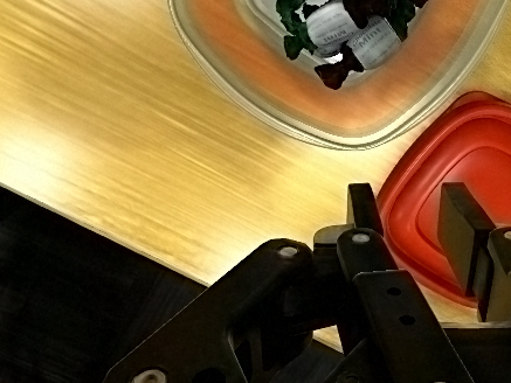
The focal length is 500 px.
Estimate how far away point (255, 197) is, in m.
0.29
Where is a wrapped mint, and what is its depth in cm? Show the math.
Location: (322, 27)
Opposite edges: (326, 4), (344, 40)
Apparent size = sqrt((344 - 326)**2 + (40 - 4)**2) = 40 px
Real size ~ 1.8 cm
Depth = focal length * real size / apparent size = 500 * 1.8 / 40 = 22.5 cm
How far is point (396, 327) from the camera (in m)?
0.09
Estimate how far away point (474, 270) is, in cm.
14.0
